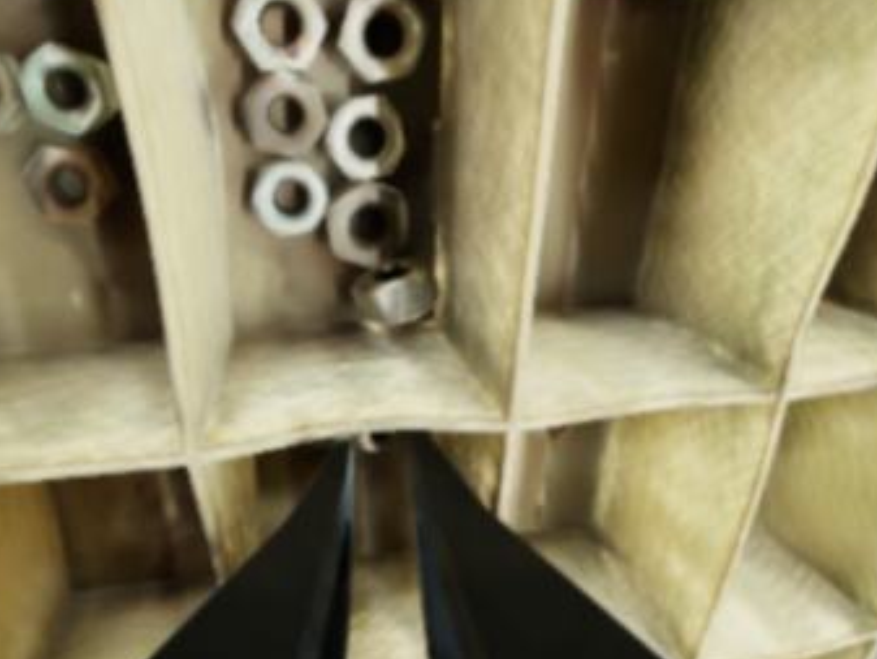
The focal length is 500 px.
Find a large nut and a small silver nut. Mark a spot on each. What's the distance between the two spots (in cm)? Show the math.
Large nut: at (402, 9), depth ~ 7.5 cm
Small silver nut: at (386, 147), depth ~ 8.3 cm
Gap in the image plane ~ 1.8 cm
Depth gap = 8.3 - 7.5 = 0.8 cm
Straight-line distance = sqrt(gap in the image plane**2 + depth gap**2) = sqrt(1.8**2 + 0.8**2) = 2.0 cm
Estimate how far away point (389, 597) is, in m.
0.114
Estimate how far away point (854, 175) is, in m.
0.065
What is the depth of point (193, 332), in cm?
6.5
